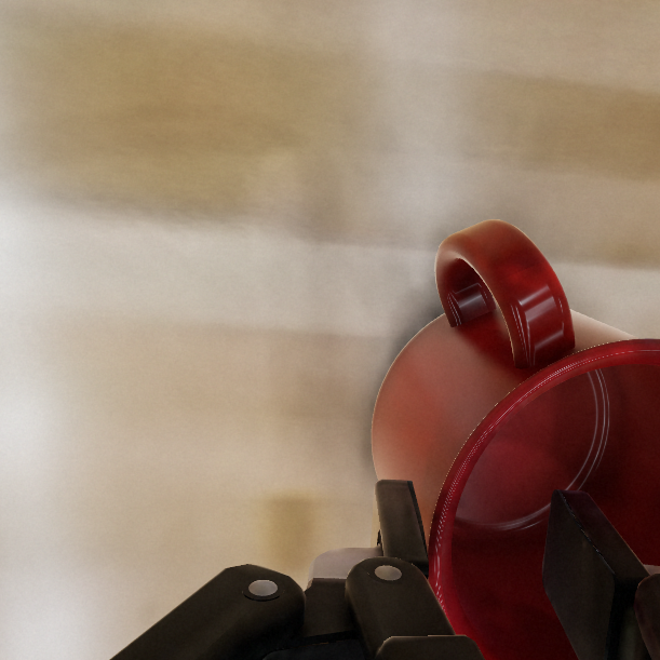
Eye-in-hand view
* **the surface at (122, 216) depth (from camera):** 0.22 m
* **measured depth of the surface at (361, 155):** 0.22 m
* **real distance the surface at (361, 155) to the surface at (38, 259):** 0.09 m
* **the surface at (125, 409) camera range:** 0.23 m
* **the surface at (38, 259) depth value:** 0.22 m
